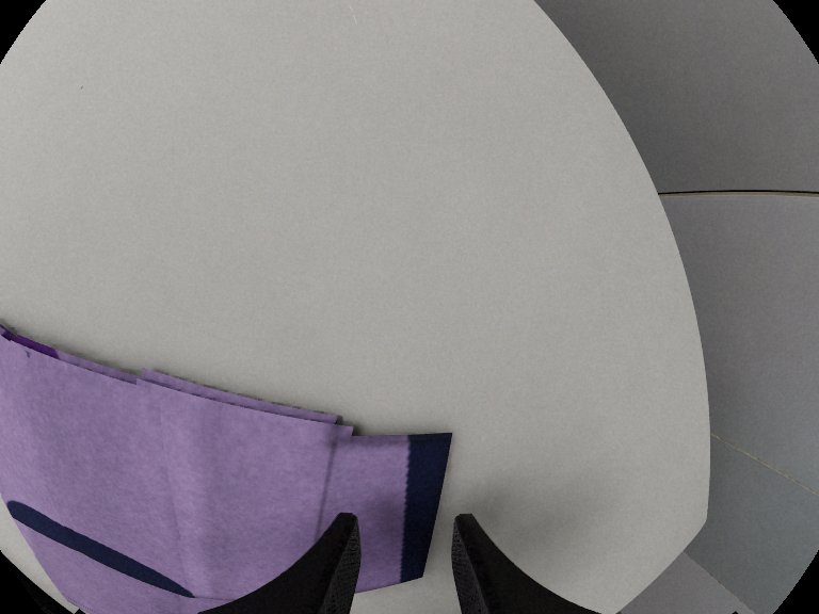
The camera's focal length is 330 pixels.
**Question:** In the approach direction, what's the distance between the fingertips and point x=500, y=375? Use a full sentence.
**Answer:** The along-axis distance from the fingertips to point x=500, y=375 works out to 34 mm.

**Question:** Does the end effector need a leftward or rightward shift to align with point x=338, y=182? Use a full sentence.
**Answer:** In the photo, point x=338, y=182 is found to the left of the gripper.

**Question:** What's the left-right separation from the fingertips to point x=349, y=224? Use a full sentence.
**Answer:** Relative to the jaws, the side-to-side position of point x=349, y=224 is 18 mm to the left.

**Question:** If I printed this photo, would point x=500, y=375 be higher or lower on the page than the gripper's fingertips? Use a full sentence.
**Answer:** Point x=500, y=375 is higher in the photo.

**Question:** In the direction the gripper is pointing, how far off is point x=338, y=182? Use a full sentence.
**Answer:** The gripper's remaining advance to be level with point x=338, y=182 is 10 mm.

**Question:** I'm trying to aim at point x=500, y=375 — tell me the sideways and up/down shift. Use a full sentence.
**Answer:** To point right at point x=500, y=375, I need to shift 38 mm to the right and 52 mm up.

